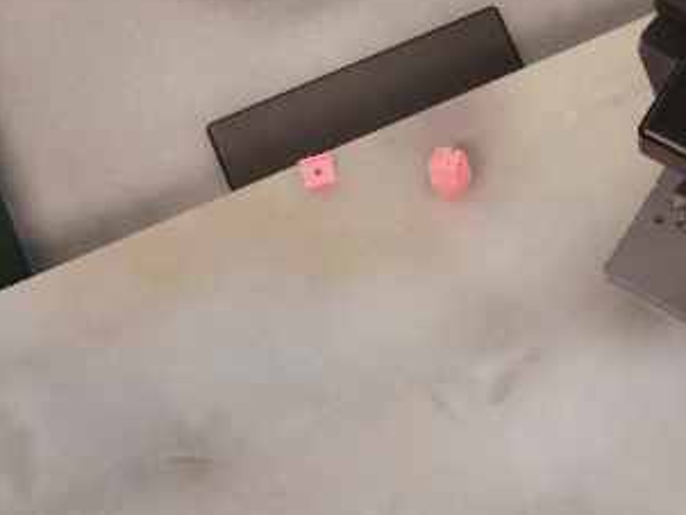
Question: How far into the scene is the surface at (73,223), counting from the camera?
A: 4 feet B: 11 feet C: 6 feet
Answer: C: 6 feet

Question: How far into the scene is the surface at (491,284), counting from the camera?
A: 21 feet B: 2 feet C: 9 feet D: 4 feet
Answer: D: 4 feet

Question: How far into the scene is the surface at (196,373), counting from the camera?
A: 8 feet B: 4 feet
Answer: B: 4 feet

